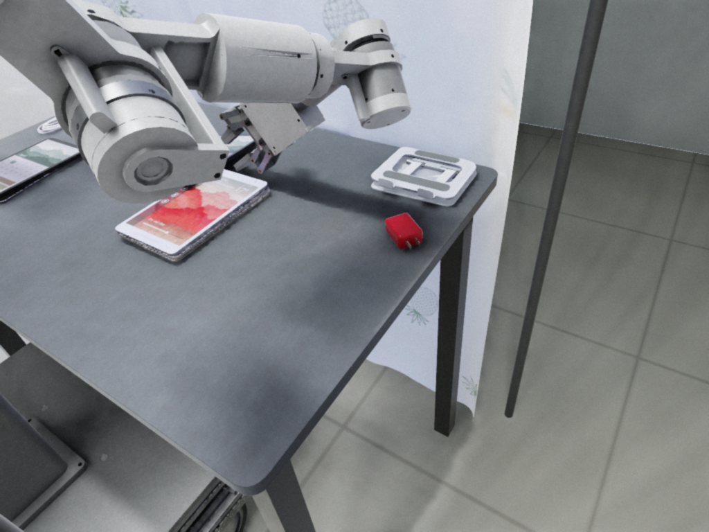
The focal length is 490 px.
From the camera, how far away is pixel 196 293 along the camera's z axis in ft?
2.03

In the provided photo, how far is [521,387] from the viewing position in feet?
4.36

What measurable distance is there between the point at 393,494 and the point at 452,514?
0.456 ft

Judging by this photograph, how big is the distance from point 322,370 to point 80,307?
338 millimetres

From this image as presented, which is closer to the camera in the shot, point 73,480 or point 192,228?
point 192,228

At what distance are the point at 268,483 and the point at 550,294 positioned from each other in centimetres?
135.2

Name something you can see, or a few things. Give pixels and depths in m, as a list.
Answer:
- white folded tablet stand (424, 175): 0.772 m
- red plug charger (398, 224): 0.650 m

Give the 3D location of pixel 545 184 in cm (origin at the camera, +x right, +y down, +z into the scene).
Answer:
(81.0, -34.5, 206.0)

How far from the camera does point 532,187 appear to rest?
6.733ft

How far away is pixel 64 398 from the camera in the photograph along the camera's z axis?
915 millimetres

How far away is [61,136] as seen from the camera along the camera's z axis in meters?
1.03

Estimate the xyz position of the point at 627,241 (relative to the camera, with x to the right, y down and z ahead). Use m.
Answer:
(0.980, -0.088, 1.741)

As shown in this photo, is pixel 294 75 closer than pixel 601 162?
Yes

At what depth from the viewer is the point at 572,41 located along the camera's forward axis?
7.073 ft

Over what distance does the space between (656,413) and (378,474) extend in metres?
0.72

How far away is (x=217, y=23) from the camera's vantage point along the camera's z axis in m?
0.39

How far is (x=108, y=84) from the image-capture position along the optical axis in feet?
0.97

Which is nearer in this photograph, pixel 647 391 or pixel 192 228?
pixel 192 228
